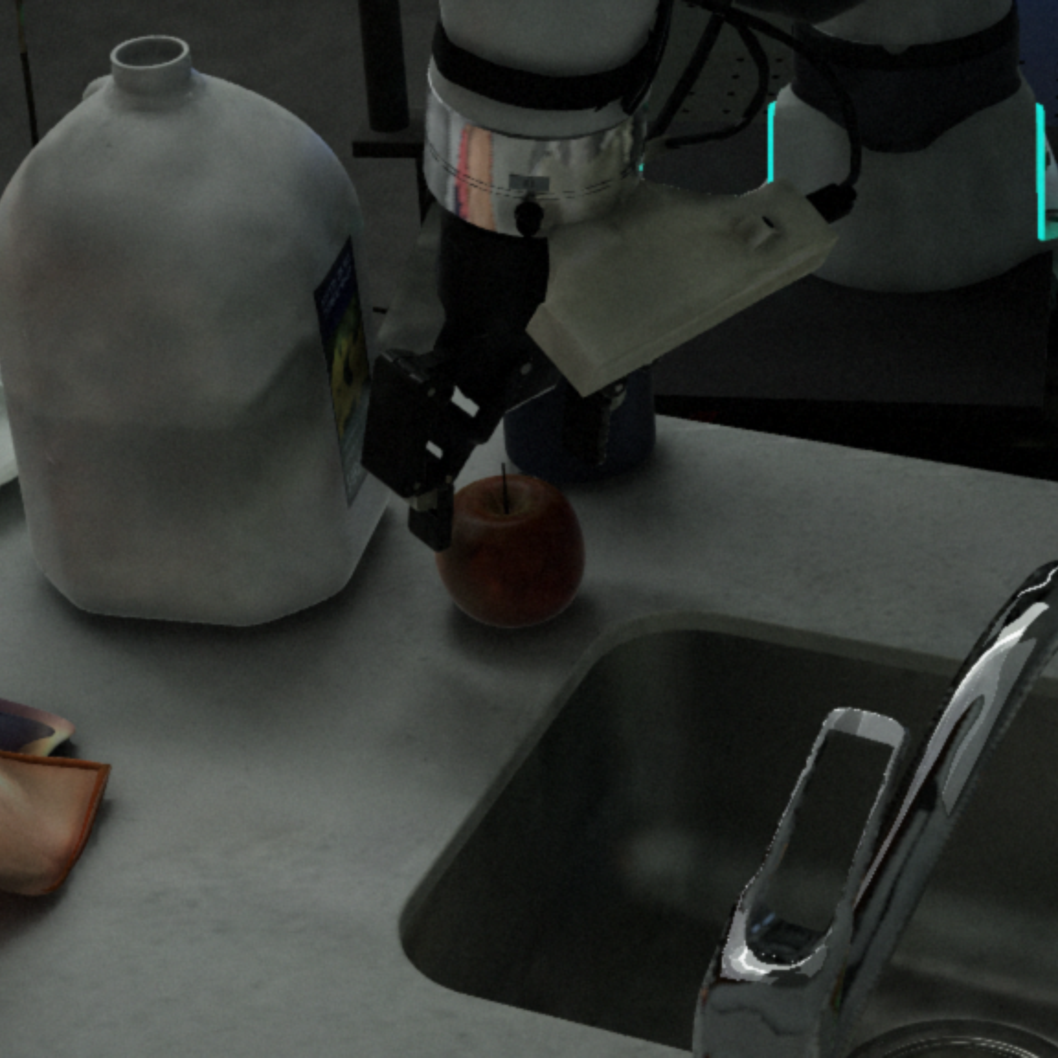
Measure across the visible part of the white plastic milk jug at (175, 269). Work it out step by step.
True size ≈ 25.6 cm
Opposite edges: (150, 36), (214, 624)
Size in the image = √((214 - 150)² + (624 - 36)²) = 591 px
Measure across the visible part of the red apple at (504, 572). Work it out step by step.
True size ≈ 6.7 cm
Opposite edges: (487, 624), (538, 479)
Size in the image = √((538 - 487)² + (624 - 479)²) = 154 px
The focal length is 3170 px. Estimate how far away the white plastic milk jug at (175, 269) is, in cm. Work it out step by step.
Distance from the camera = focal length · true size / size in the image = 3170 · 25.6 / 591 = 137.3 cm
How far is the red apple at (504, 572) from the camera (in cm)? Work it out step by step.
Distance from the camera = focal length · true size / size in the image = 3170 · 6.7 / 154 = 137.9 cm
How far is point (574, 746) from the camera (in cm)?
140.1
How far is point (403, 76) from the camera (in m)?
1.99
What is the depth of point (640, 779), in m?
1.45
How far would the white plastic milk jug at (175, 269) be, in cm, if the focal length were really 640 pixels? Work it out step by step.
Distance from the camera = focal length · true size / size in the image = 640 · 25.6 / 591 = 27.7 cm
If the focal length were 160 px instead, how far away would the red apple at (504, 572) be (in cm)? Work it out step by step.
Distance from the camera = focal length · true size / size in the image = 160 · 6.7 / 154 = 7.0 cm
